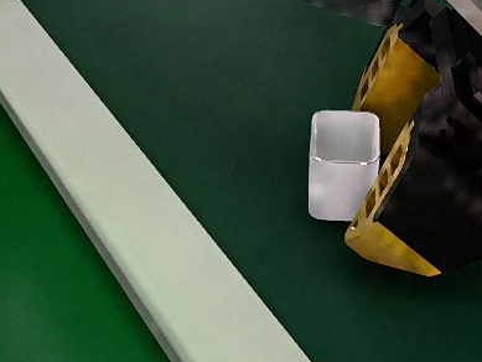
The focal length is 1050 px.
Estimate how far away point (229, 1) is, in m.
0.62
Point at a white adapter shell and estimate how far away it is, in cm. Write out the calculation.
Position in the image: (358, 135)
Edge pixels: (343, 110), (343, 220)
Size in pixels = 220 - 110 = 110 px
Real size: about 4.9 cm
Distance from the camera = focal length * real size / size in pixels = 1050 * 4.9 / 110 = 46.8 cm
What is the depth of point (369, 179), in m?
0.44
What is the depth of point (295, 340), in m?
0.40
